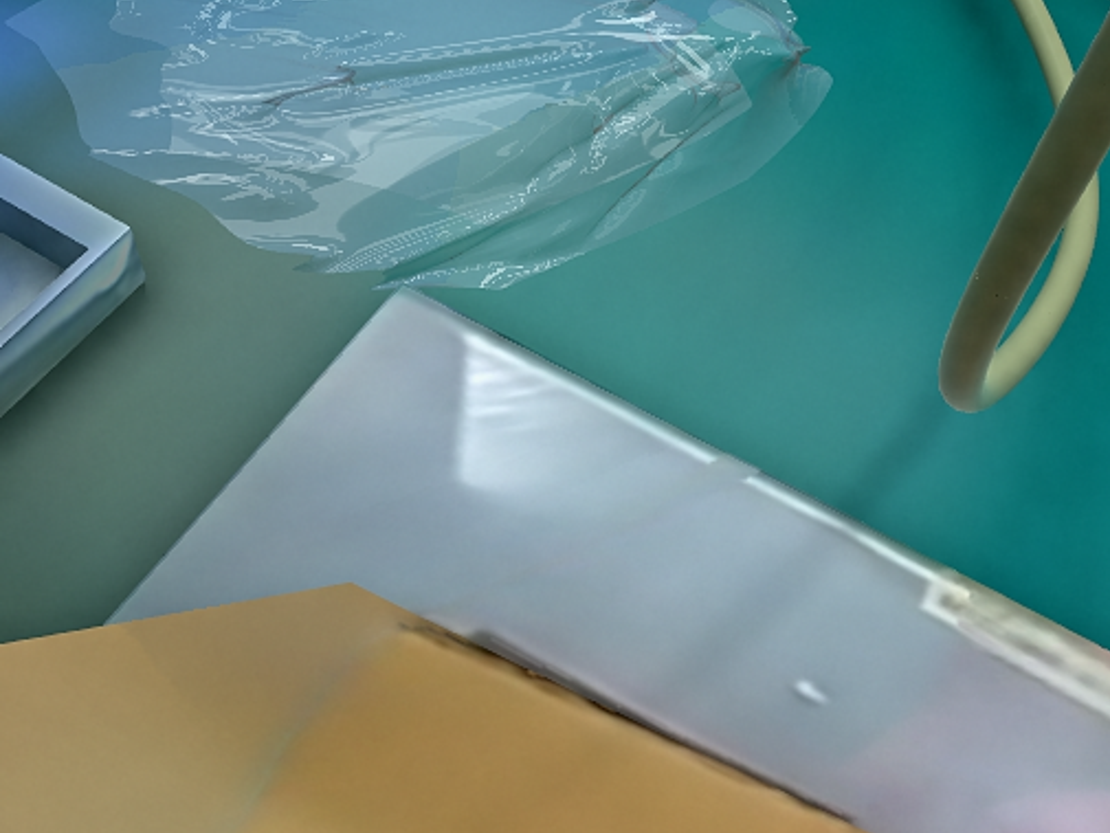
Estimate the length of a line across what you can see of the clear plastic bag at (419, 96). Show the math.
Actual size ≈ 20.6 cm
Endpoints: (103, 161), (797, 19)
Apparent size = √((797 − 103)² + (161 − 19)²) = 708 px
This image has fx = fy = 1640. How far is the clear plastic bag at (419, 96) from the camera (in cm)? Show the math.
Distance = focal length × actual size ÷ apparent size = 1640 × 20.6 ÷ 708 = 47.7 cm
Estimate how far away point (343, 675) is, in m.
0.395
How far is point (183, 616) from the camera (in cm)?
40.0
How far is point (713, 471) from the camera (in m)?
0.439
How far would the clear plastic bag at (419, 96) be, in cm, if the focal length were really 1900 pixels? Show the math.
Distance = focal length × actual size ÷ apparent size = 1900 × 20.6 ÷ 708 = 55.3 cm
